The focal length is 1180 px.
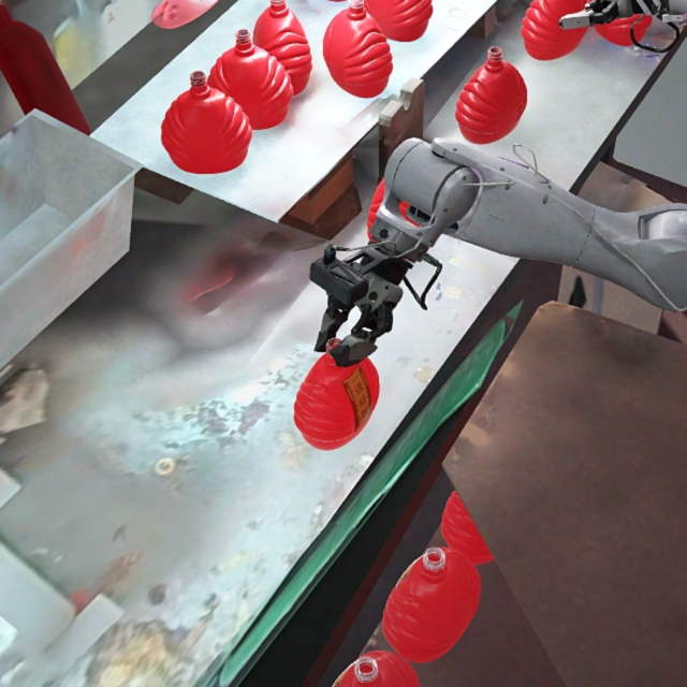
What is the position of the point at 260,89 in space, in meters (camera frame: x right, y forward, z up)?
(-0.127, 1.811, 0.389)

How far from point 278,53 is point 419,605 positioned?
0.95 m

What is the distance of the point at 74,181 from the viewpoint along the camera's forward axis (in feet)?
6.14

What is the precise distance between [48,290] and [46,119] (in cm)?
30.6

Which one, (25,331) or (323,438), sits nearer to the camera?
(323,438)

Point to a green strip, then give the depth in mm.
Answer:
[378,485], 1547 mm

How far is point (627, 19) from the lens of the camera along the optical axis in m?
2.13

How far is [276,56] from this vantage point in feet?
6.12

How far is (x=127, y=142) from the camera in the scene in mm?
1870

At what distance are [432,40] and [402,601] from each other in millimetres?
1081

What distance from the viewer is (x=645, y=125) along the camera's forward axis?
298.3 centimetres

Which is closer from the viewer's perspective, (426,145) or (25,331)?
(426,145)

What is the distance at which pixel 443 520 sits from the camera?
142.9 cm

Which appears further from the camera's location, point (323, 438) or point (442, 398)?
point (442, 398)

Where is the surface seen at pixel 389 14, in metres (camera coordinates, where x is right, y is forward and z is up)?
(0.076, 1.980, 0.551)

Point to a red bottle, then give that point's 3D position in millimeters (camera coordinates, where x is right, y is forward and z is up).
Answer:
(347, 55), at (6, 1864, 454)

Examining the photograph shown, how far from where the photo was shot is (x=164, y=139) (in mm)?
1770

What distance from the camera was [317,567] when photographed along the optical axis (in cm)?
146.8

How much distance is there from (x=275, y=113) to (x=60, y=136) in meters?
0.34
